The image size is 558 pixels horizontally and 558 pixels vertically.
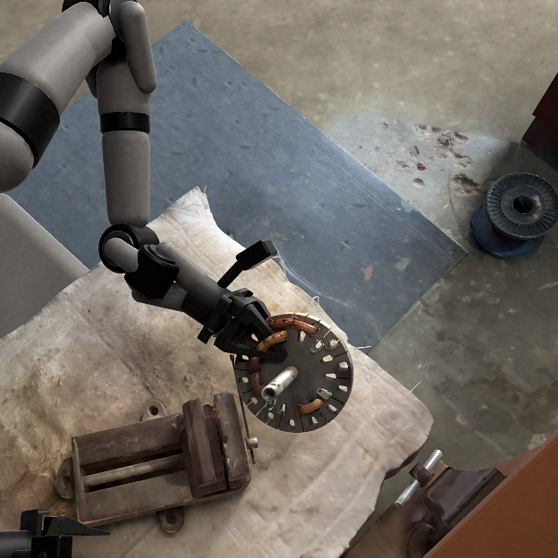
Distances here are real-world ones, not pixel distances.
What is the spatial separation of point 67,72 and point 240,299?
0.326 metres

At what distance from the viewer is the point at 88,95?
161.8cm

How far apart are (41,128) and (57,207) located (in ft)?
2.689

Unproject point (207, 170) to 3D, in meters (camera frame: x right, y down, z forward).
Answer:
(-0.158, -0.238, 1.553)

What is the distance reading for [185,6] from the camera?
173.2 centimetres

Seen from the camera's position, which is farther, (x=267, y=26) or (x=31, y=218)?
(x=267, y=26)

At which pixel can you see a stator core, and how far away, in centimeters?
(282,384), 80.2 centimeters

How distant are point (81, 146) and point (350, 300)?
2.255ft

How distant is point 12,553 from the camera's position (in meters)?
0.780

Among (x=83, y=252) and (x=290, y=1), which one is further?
(x=290, y=1)

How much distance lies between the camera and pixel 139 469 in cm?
95.8

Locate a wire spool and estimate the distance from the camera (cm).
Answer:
(538, 207), 143.6 cm

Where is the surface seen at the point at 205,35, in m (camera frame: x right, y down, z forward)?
(-0.176, -0.580, 1.692)

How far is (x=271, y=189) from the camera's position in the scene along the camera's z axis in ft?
5.052

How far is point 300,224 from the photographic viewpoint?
1.511m

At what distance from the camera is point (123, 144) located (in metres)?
0.893

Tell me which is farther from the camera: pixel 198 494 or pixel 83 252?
pixel 83 252

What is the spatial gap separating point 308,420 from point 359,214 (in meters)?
0.732

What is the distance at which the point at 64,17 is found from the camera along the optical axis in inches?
31.72
